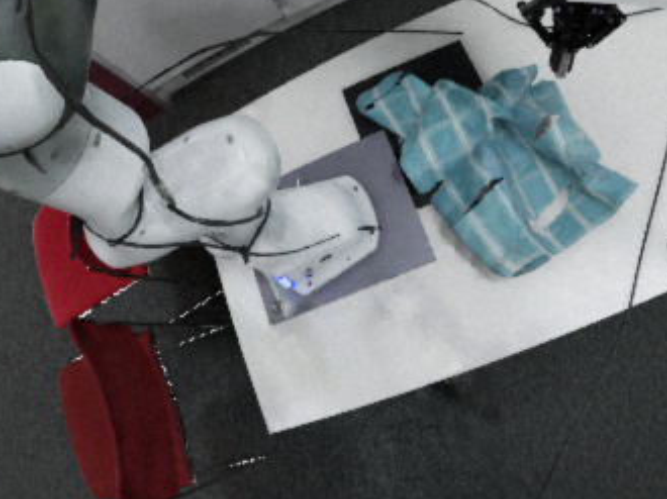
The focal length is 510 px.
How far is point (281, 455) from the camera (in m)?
1.594
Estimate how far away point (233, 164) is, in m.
0.469
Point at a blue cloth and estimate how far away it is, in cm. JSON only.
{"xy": [453, 146], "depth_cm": 75.5}
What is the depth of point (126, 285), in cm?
131.7
